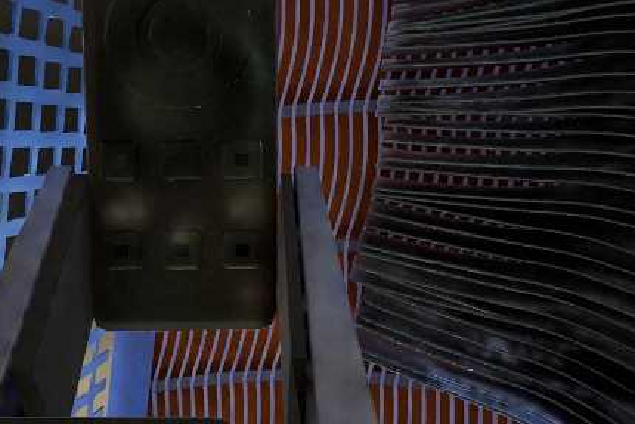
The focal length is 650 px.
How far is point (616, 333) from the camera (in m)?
0.232
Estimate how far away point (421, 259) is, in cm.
24.9
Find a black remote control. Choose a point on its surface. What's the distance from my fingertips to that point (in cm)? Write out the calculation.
Where the fingertips would meet: pixel (187, 218), depth ≈ 12.4 cm
Black remote control: pixel (145, 99), depth ≈ 11.2 cm
Forward = object depth - fingertip depth = 11.2 - 12.4 = -1.2 cm
Right of the fingertips ≈ -0.6 cm
Down from the fingertips ≈ -2.1 cm
Distance = √(forward² + right² + down²) = √((-1.2)² + (-0.6)² + (-2.1)²) = 2.5 cm
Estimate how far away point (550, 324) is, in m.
0.243
